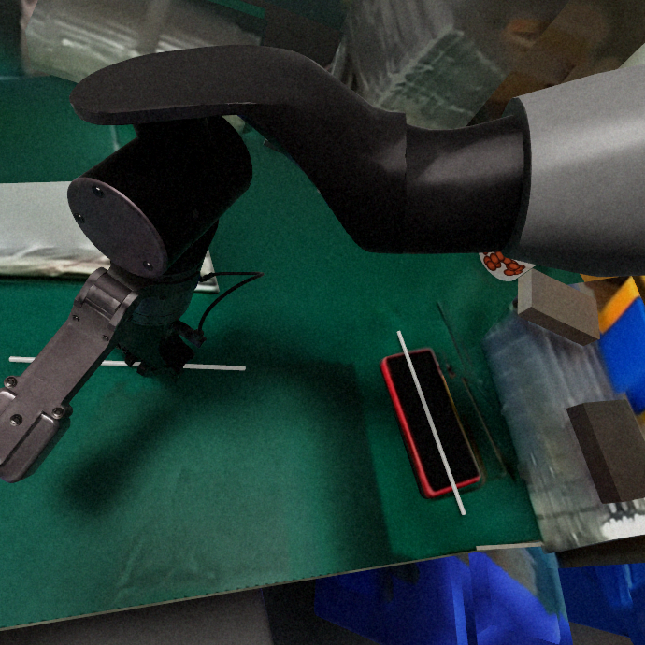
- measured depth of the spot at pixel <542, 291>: 56.8 centimeters
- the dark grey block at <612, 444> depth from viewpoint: 50.5 centimeters
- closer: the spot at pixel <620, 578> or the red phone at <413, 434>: The red phone at <413, 434>
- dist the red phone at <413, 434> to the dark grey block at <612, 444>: 20.6 centimeters
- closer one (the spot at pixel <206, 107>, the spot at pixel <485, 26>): The spot at pixel <206, 107>
